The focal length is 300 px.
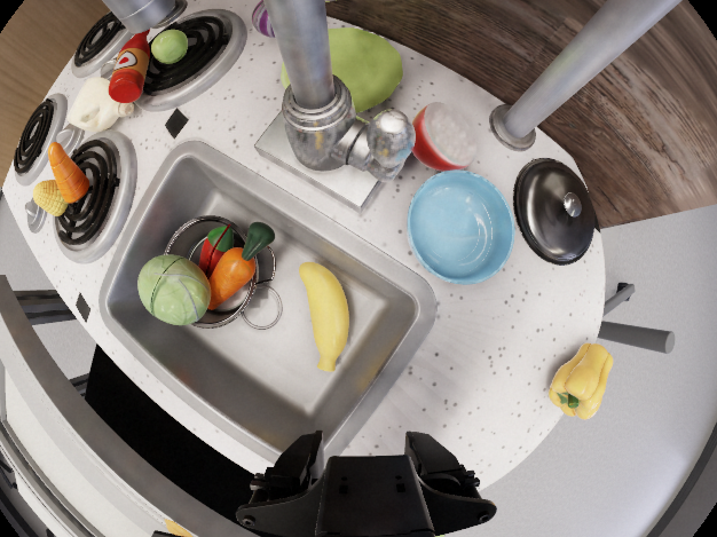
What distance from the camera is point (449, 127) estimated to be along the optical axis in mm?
177

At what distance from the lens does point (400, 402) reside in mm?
203

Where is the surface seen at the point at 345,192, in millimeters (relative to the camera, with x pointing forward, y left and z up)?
(190, 9, 50)

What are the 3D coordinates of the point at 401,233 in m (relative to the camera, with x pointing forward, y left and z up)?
(0.208, -0.031, 0.025)

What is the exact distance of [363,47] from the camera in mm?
207

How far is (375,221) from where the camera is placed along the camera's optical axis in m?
0.208

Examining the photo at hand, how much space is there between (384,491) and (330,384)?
21.0cm

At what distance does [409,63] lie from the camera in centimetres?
21.3

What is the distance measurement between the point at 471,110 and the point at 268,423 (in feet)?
1.042

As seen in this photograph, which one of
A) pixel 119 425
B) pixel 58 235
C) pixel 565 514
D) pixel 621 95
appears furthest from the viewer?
pixel 565 514

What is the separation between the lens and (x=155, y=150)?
208mm

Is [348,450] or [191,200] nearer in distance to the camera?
[348,450]

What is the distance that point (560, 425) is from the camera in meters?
0.750

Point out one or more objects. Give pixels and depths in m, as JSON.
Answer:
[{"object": "red sauce bottle", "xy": [131, 54], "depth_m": 0.158}, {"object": "yellow banana", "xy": [333, 301], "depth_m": 0.238}, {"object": "dark pot lid", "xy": [557, 218], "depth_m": 0.197}, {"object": "green cabbage", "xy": [170, 295], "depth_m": 0.192}, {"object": "light blue bowl", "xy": [447, 222], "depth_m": 0.206}, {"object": "faucet handle", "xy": [387, 141], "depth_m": 0.110}]

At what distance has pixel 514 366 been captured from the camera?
20.5 cm

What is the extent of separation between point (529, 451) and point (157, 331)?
14.38 inches

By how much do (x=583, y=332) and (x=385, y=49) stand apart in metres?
0.303

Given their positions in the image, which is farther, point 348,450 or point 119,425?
point 119,425
